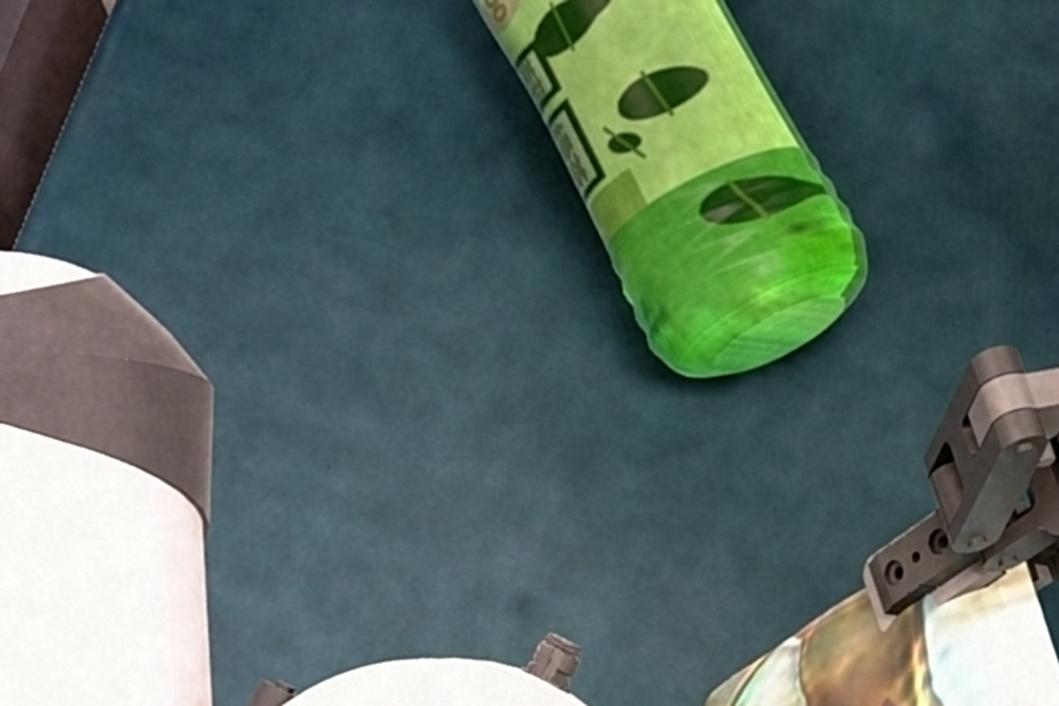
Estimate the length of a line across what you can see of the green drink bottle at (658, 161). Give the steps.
Real size: about 5.9 cm
Endpoints: (583, 200), (779, 101)
Size in the image = sqrt((779 - 583)^2 + (200 - 101)^2) = 220 px
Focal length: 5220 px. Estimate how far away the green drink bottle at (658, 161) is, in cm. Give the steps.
Distance = focal length * real size / size in the image = 5220 * 5.9 / 220 = 140.0 cm
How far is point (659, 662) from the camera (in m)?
1.42
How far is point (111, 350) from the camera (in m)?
1.01
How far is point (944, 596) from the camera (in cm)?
128.1
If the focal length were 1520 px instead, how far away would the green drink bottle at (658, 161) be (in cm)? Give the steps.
Distance = focal length * real size / size in the image = 1520 * 5.9 / 220 = 40.8 cm
